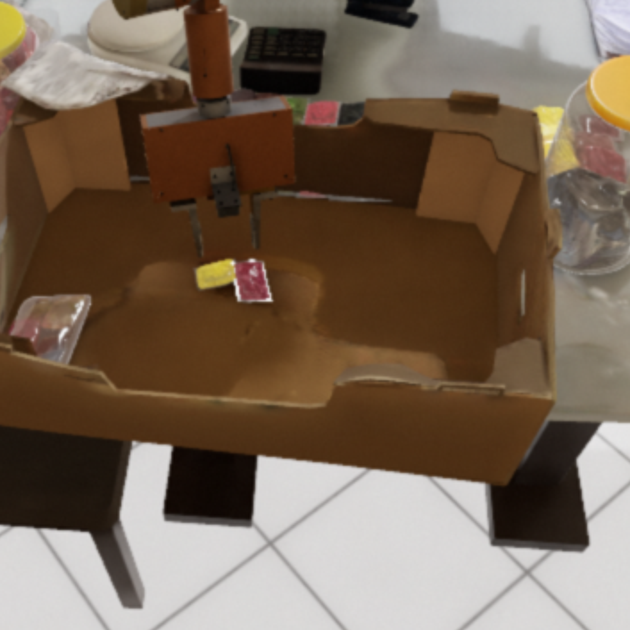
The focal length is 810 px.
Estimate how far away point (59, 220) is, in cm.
105.7
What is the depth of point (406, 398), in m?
0.721
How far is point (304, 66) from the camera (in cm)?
117.2
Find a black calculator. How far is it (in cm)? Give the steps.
Position in the image: (277, 63)
Opposite edges: (243, 59), (322, 62)
Apparent size = √((322 - 243)² + (62 - 59)²) = 79 px
Physical size ≈ 11.7 cm
Depth = focal length × physical size / apparent size = 810 × 11.7 / 79 = 120.0 cm
